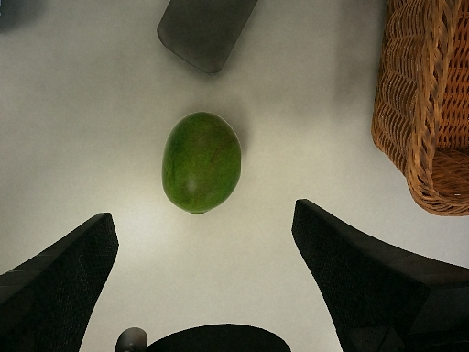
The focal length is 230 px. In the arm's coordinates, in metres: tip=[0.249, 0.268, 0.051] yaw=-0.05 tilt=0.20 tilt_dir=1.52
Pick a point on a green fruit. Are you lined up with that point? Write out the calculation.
Green fruit: pixel (190, 183)
Where the gripper would land: (208, 190)
Error right in the image ~ -0.012 m
Error up in the image ~ 0.005 m
Image right, in the arm's axes = (cos(yaw), sin(yaw)) = (cos(-0.05), sin(-0.05)) = (0.999, -0.050)
Image up, in the arm's axes = (-sin(yaw), cos(yaw)) = (0.050, 0.999)
Move = error right * image right + error up * image up = -0.012 * (0.999, -0.050) + 0.005 * (0.050, 0.999) = (-0.012, 0.006) m
New position = tip + move = (0.249, 0.268) + (-0.012, 0.006) = (0.237, 0.274) m
Distance to move = sqrt((-0.012)**2 + 0.006**2) = 0.013 m
Lined up (within 0.02 m)? 0.013 < 0.02, so yes
